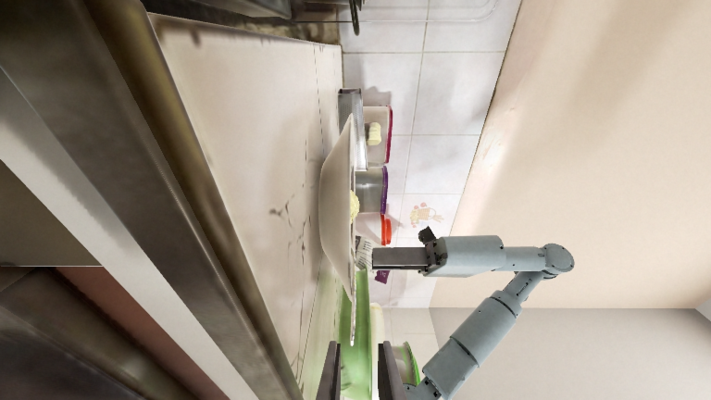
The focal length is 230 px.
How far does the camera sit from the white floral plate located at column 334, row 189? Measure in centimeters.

Around 21.0 centimeters.

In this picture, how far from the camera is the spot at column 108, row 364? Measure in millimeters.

Around 129 millimeters.

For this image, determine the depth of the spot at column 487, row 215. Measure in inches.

Around 32.7 inches.

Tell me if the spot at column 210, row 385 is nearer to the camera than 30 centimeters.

Yes.

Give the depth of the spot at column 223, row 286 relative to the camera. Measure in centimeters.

Around 7.4 centimeters.

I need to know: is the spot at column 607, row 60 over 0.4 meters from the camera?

Yes.

